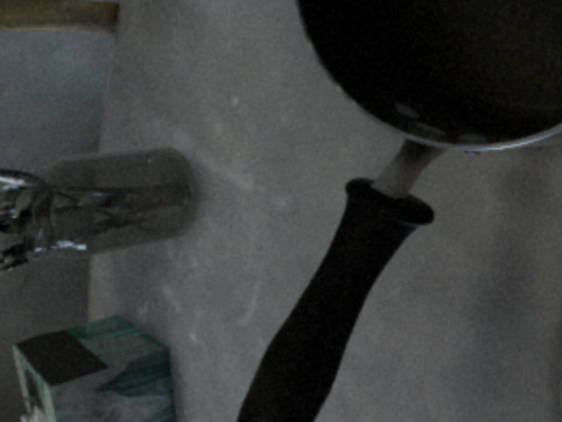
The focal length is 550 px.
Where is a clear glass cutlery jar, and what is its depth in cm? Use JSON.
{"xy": [90, 196], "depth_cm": 36.0}
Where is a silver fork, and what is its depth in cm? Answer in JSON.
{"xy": [14, 254], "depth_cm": 37.0}
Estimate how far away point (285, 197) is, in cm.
36.2
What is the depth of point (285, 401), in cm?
21.5
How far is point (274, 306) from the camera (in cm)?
39.2
